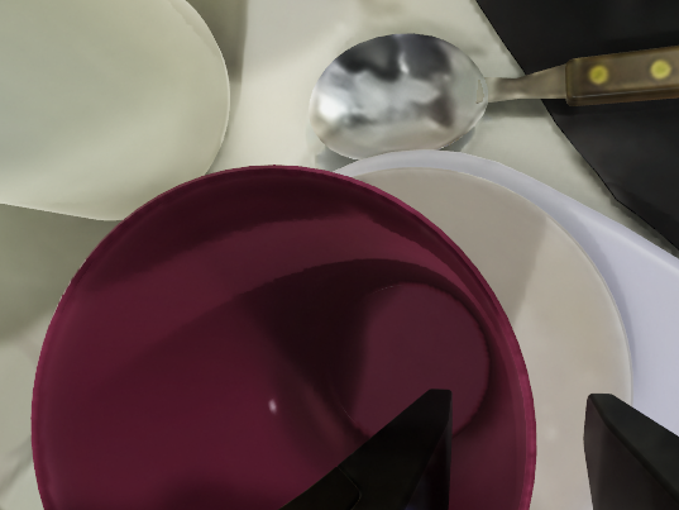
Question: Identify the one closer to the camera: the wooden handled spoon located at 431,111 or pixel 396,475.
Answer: pixel 396,475

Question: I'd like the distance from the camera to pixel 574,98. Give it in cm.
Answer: 20.6

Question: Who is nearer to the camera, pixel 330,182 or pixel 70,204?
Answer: pixel 330,182

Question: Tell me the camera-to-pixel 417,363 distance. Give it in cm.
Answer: 20.0

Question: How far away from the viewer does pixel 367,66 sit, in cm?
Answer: 23.8

